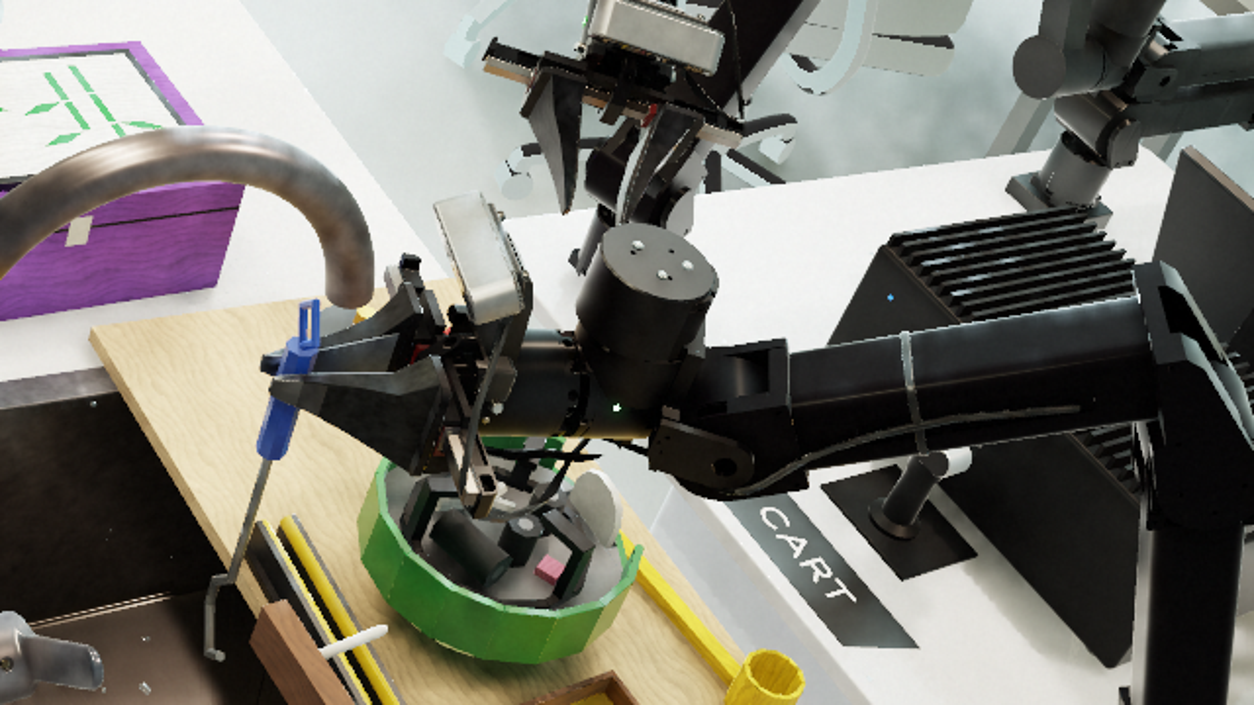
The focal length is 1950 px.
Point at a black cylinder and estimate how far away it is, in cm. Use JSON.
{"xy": [467, 553], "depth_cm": 109.5}
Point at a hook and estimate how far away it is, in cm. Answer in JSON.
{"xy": [277, 431], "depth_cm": 97.8}
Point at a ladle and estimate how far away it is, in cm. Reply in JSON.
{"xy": [786, 676], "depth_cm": 116.7}
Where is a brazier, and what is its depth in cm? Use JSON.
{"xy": [510, 627], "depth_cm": 106.9}
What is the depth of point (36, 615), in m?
1.311
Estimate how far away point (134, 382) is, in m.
1.195
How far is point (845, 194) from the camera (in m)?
1.828
